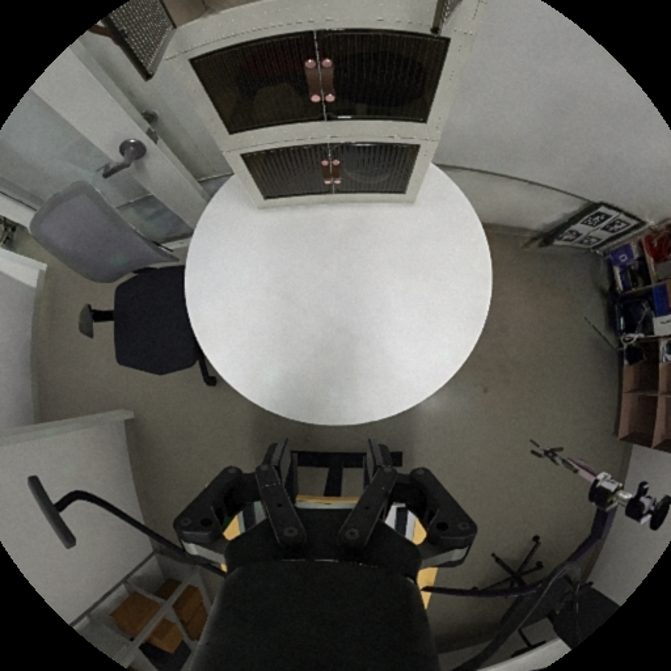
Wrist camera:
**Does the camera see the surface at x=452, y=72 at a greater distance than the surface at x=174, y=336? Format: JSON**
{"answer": false}

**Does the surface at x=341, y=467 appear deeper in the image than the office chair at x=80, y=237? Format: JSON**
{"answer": true}

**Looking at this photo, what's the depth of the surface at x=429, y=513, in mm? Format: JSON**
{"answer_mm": 114}

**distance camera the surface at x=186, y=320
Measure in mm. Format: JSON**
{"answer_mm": 932}

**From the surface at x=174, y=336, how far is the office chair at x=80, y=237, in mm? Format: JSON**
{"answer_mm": 545}

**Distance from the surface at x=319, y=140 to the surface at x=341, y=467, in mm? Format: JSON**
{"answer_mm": 1164}

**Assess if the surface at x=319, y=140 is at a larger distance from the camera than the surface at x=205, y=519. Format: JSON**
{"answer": true}

